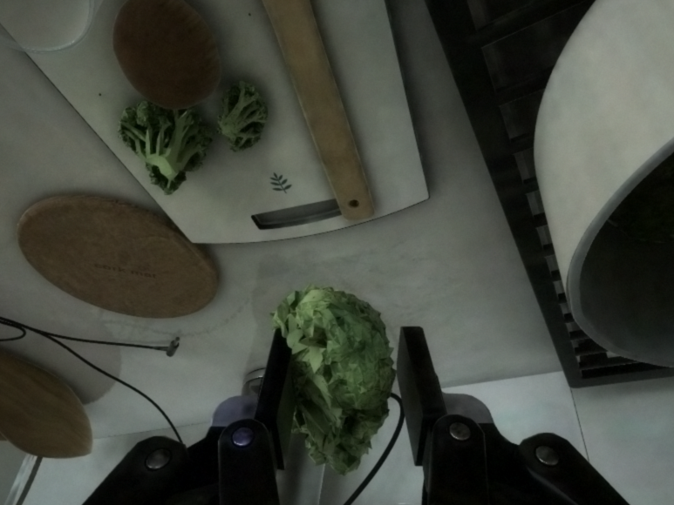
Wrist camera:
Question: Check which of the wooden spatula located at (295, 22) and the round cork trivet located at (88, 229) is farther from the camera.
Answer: The round cork trivet.

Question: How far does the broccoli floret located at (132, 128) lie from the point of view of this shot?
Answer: 29.8 cm.

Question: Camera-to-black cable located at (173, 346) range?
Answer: 57.6 cm.

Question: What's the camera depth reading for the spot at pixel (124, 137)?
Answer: 30.6 cm.

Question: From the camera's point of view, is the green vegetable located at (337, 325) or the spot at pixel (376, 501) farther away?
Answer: The spot at pixel (376, 501).

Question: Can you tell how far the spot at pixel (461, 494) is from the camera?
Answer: 9.1 cm.

